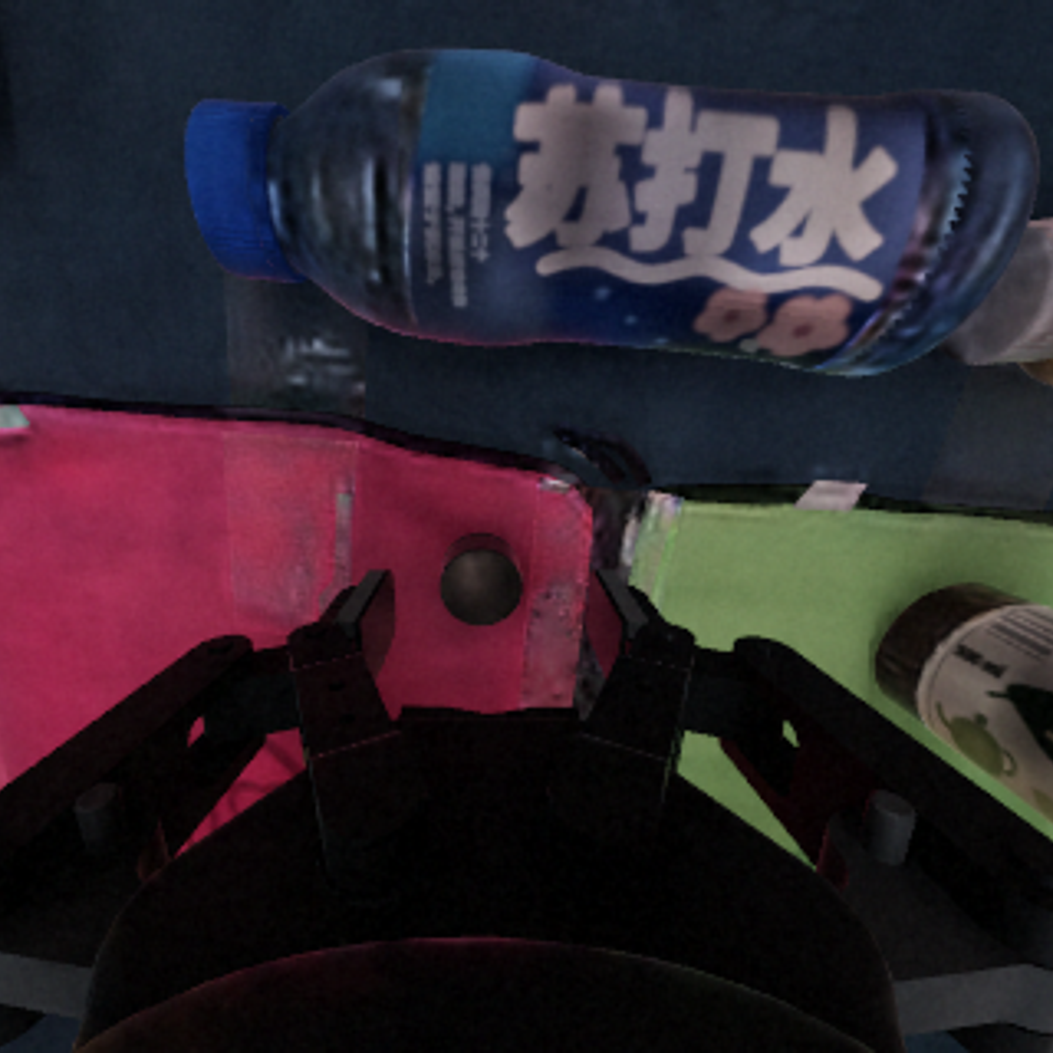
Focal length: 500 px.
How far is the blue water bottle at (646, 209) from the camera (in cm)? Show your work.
Real span ~ 18.0 cm
Edge pixels: (266, 179), (1019, 240)
Span in the image = sqrt((1019 - 266)**2 + (240 - 179)**2) = 755 px
Depth = focal length * real span / span in the image = 500 * 18.0 / 755 = 11.9 cm
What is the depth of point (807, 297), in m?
0.127
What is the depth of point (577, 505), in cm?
20.2
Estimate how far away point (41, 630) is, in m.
0.217
